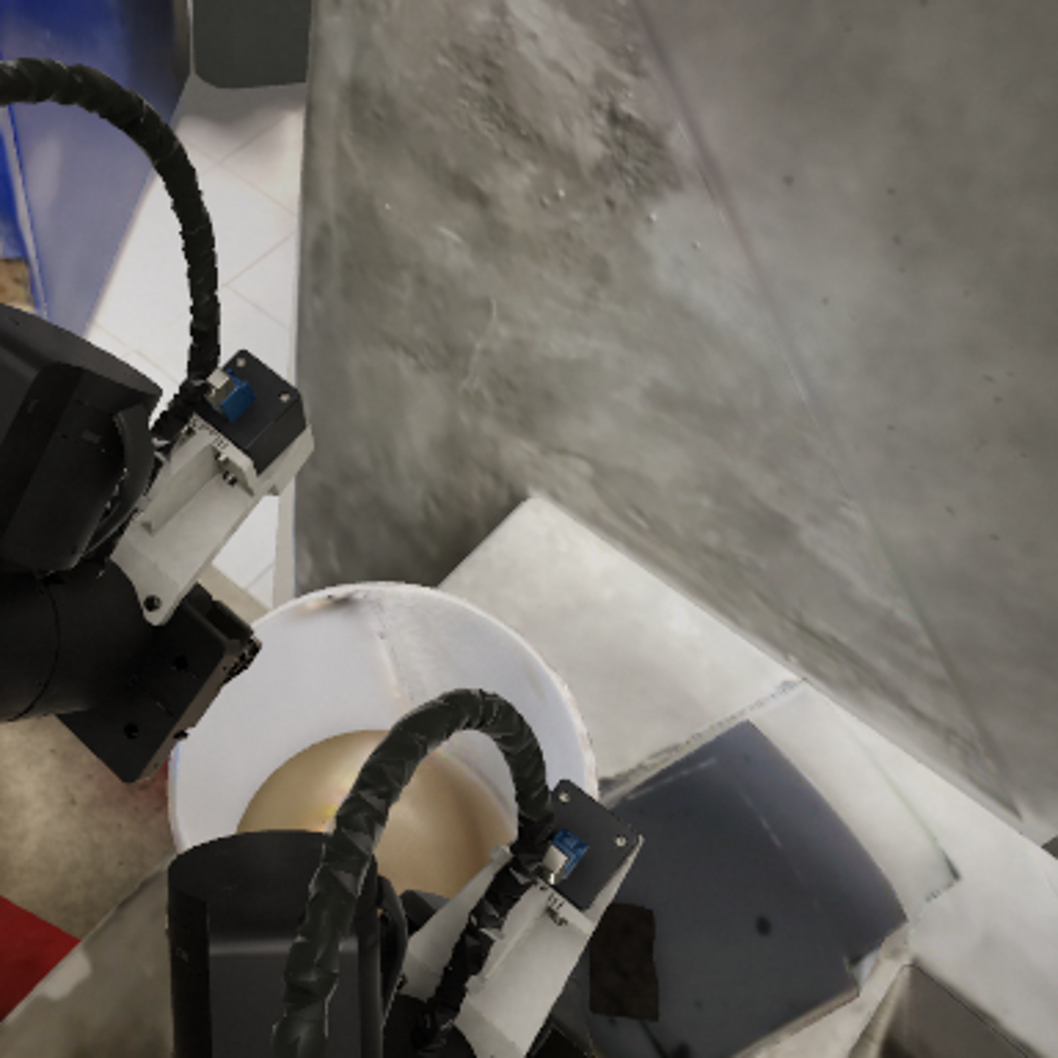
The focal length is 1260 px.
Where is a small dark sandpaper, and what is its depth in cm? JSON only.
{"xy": [637, 990], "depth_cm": 66.7}
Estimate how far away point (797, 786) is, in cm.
73.8
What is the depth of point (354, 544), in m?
1.068
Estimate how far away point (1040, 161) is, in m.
0.499
